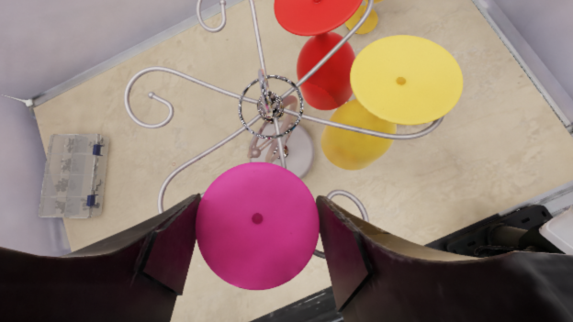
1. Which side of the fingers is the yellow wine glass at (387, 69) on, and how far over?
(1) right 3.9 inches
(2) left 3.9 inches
(1) right 3.9 inches
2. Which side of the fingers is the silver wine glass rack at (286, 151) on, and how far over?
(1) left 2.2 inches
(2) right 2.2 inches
(2) right 2.2 inches
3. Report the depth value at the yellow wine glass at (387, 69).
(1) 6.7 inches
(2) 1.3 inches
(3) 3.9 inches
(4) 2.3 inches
(1) 6.7 inches
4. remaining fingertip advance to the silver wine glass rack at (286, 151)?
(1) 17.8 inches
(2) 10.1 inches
(2) 10.1 inches
